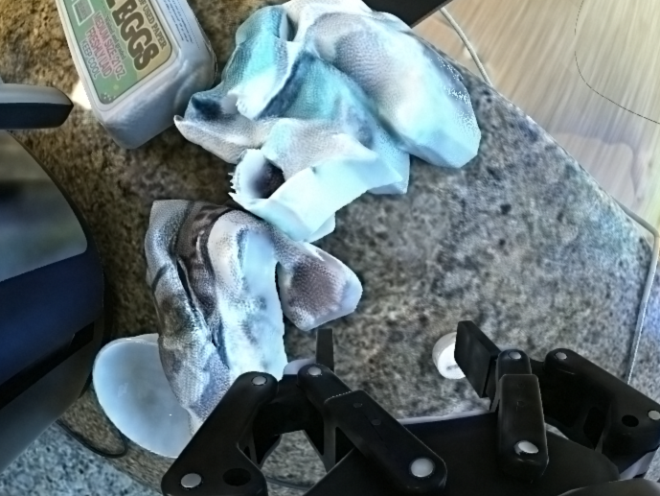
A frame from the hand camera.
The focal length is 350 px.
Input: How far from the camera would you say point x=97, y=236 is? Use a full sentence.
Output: Looking through the camera, point x=97, y=236 is about 11.4 inches away.
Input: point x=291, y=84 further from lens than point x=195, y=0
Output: no
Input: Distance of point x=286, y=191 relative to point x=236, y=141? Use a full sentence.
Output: The actual distance between point x=236, y=141 and point x=286, y=191 is close to 2.8 inches.
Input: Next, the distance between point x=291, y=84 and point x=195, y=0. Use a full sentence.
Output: The straight-line distance between point x=291, y=84 and point x=195, y=0 is 5.9 inches.
